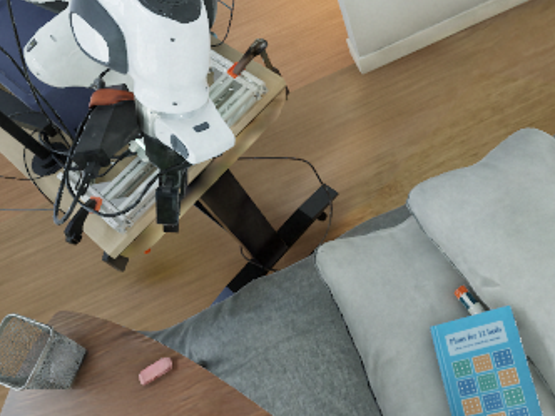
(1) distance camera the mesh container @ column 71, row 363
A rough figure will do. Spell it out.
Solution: Ninety-eight centimetres.
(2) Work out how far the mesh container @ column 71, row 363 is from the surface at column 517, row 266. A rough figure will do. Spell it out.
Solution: Seventy-nine centimetres.
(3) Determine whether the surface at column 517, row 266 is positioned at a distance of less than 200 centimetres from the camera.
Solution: Yes.
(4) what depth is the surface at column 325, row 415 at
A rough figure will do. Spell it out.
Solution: One hundred thirty-three centimetres.
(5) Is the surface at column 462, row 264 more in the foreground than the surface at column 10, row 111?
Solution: Yes.
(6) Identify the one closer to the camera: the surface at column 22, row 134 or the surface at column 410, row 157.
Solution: The surface at column 22, row 134.
